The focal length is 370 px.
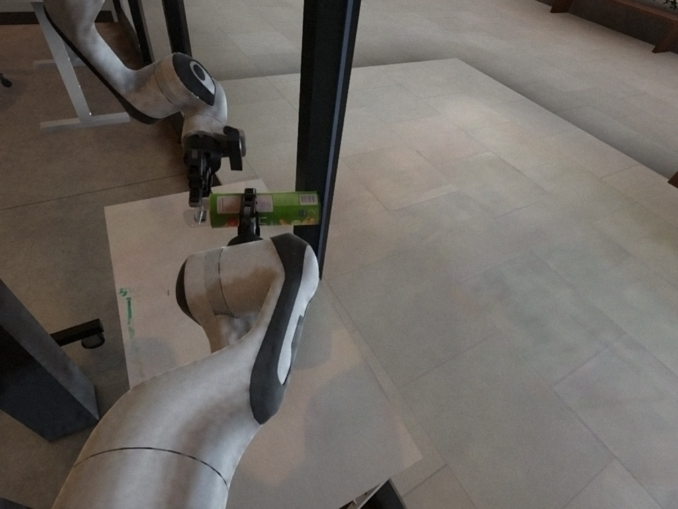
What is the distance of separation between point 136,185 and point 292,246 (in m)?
1.99

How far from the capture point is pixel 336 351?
0.71 m

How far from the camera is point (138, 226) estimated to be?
86.7 cm

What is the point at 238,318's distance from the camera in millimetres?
483

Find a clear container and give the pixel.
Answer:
(192, 216)

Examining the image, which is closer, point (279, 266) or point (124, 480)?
point (124, 480)

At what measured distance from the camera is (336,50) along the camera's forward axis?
65.1 centimetres

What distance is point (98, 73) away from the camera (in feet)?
2.22

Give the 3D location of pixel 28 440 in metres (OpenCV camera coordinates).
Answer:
(-1.000, 0.597, 1.176)

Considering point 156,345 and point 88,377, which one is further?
point 88,377

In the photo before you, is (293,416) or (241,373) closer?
(241,373)

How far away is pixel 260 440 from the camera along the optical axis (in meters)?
0.59

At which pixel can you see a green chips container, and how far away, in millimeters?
[270, 203], 696 millimeters

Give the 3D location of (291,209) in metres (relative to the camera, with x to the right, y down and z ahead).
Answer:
(-0.091, -0.087, 0.704)

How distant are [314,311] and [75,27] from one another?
25.13 inches

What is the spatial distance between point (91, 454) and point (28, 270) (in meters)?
1.82

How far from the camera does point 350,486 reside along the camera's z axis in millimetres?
561

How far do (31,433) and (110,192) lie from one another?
4.113 ft

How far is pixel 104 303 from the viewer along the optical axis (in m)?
1.54
